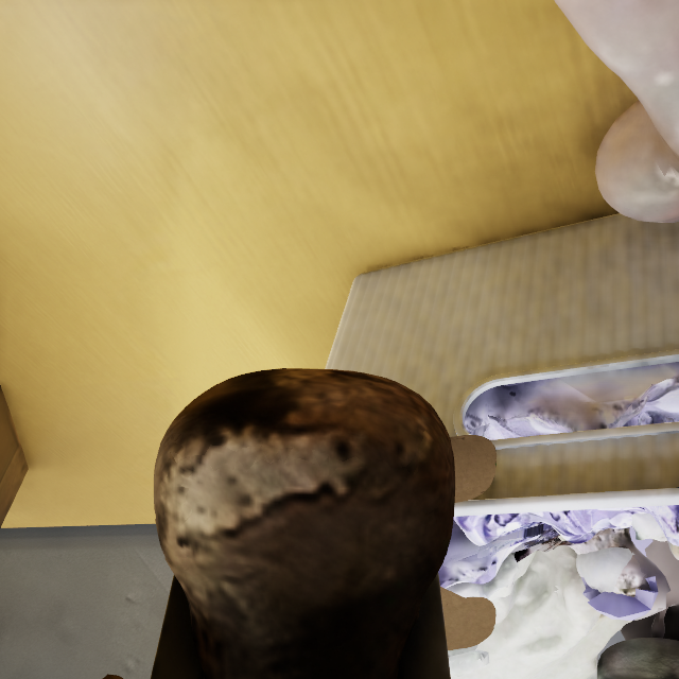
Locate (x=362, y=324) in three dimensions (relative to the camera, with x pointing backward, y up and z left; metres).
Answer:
(-0.405, 0.008, -0.012)

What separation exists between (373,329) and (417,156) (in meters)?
0.088

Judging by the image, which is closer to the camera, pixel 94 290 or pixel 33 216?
pixel 33 216

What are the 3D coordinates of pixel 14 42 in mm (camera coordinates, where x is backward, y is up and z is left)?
(-368, 140, 153)

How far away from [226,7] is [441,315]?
169mm

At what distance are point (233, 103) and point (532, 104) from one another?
0.451 ft

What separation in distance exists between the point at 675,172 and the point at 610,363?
2.99 inches

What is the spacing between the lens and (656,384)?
0.976ft

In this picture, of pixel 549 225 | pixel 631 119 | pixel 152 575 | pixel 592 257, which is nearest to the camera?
pixel 631 119

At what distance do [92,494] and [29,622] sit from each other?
0.492ft

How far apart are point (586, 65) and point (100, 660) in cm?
64.5

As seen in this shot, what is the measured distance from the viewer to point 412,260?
42.6cm

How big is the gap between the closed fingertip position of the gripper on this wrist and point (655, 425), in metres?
0.193

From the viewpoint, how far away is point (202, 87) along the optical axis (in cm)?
36.6

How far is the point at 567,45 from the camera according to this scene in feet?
1.032

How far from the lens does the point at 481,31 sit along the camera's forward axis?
31.7cm

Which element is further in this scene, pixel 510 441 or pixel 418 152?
pixel 418 152

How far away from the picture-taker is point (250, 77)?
14.05 inches

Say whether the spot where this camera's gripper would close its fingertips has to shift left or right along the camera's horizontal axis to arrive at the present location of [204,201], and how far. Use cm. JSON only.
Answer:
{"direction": "left", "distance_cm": 6.8}

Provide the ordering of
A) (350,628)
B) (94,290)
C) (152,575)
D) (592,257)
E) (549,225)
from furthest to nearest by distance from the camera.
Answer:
1. (152,575)
2. (94,290)
3. (549,225)
4. (592,257)
5. (350,628)

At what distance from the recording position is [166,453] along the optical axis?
0.103 metres

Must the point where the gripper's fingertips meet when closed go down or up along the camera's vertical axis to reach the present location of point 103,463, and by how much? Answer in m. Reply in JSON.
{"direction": "down", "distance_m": 0.068}

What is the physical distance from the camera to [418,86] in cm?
34.3

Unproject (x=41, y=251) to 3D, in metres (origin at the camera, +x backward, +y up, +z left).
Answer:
(-0.485, 0.054, 0.185)

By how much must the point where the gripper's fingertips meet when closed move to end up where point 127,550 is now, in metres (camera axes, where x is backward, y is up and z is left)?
(-0.655, -0.169, 0.207)

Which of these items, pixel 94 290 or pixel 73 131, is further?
pixel 94 290

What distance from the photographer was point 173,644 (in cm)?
10.8
